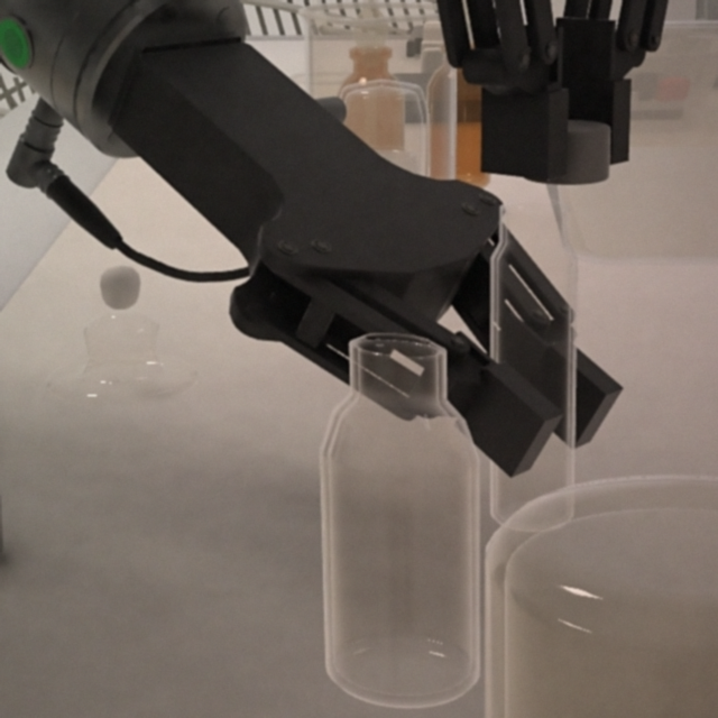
length (the clear glass container at (x=420, y=530)) (cm) ... 7.6
the clear glass container at (x=420, y=530) distance to camera (cm) ... 35.6
gripper opening for the clear glass container at (x=420, y=530) (cm) ... 3.2
